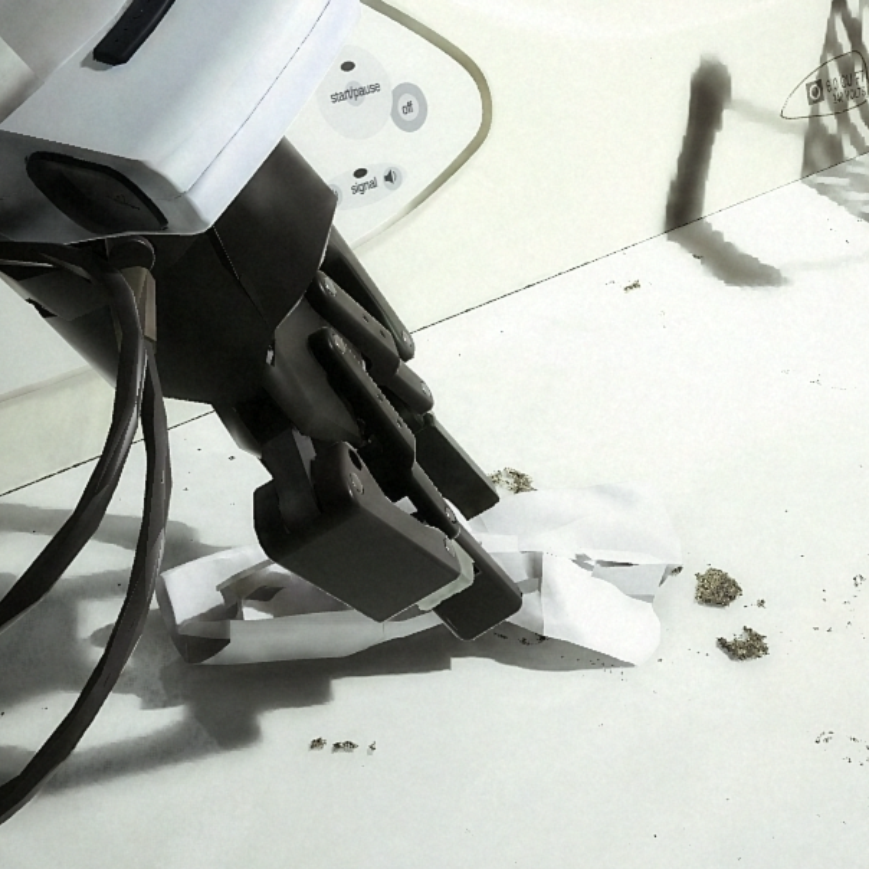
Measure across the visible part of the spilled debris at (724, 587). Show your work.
Actual size ≈ 1.4 cm
Edges: (697, 583), (742, 590)
Size in the image = √((742 - 697)² + (590 - 583)²) = 46 px
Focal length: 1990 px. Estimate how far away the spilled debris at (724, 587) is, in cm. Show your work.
Distance from the camera = focal length · actual size / size in the image = 1990 · 1.4 / 46 = 60.6 cm
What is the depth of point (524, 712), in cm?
55.7
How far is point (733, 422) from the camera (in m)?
0.697
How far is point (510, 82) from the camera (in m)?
0.762
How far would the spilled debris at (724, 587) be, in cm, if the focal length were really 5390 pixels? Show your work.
Distance from the camera = focal length · actual size / size in the image = 5390 · 1.4 / 46 = 164.0 cm
